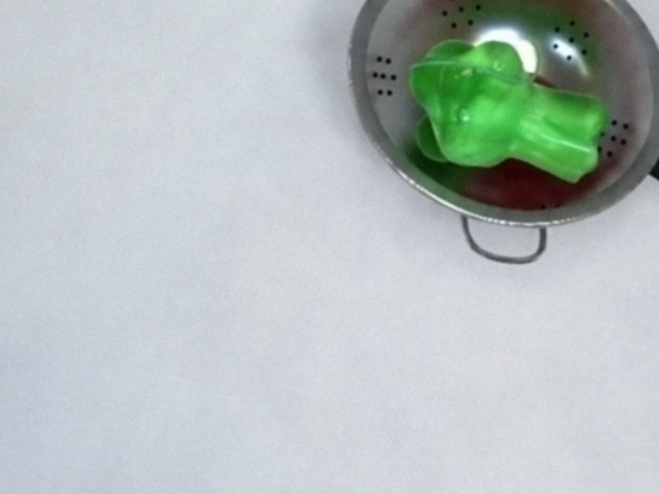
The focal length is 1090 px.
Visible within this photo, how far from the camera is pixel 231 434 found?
13.82 inches

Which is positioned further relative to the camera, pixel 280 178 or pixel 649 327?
pixel 280 178

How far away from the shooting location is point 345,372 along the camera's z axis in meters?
0.356

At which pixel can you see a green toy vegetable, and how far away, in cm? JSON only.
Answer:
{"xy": [473, 128], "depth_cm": 31.4}

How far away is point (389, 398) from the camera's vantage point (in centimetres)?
35.1

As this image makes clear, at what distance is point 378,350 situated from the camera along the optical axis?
35.8cm

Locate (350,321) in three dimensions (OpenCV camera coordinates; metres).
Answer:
(0.007, 0.024, 0.364)

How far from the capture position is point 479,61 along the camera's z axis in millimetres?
306

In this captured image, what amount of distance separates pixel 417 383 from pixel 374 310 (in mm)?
29

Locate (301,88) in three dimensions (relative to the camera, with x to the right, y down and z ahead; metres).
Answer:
(-0.010, -0.058, 0.406)

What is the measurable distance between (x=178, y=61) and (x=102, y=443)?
144 millimetres

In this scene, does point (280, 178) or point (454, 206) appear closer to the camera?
point (454, 206)

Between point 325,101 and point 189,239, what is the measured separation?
71 mm

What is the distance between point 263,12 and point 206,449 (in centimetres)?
16.9

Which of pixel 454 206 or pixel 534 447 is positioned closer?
pixel 454 206

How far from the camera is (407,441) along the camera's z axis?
1.130 ft

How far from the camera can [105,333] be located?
0.370 meters

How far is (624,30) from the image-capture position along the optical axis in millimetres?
342
